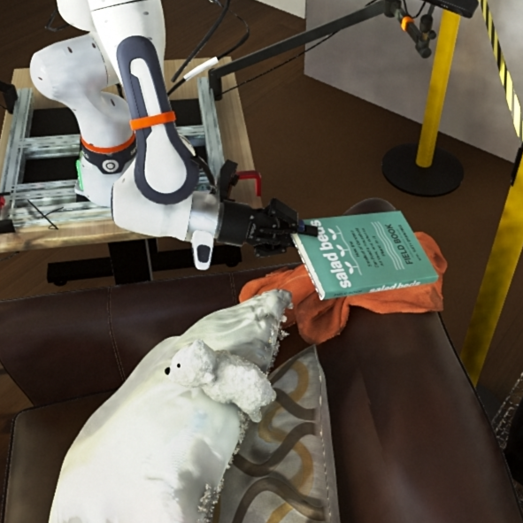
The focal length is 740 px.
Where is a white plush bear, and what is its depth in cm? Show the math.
Location: (203, 365)
Edge pixels: (175, 354), (271, 400)
Apparent size = √((271 − 175)² + (400 − 354)²) = 106 px
True size ≈ 17.2 cm
Distance from the camera = focal length × true size / apparent size = 740 × 17.2 / 106 = 120.1 cm
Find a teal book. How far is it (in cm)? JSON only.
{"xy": [342, 263], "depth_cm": 128.0}
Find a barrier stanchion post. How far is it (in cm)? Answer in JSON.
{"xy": [521, 213], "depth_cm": 156.5}
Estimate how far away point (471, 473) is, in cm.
115.2
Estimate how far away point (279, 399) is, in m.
1.293
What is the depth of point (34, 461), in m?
1.519
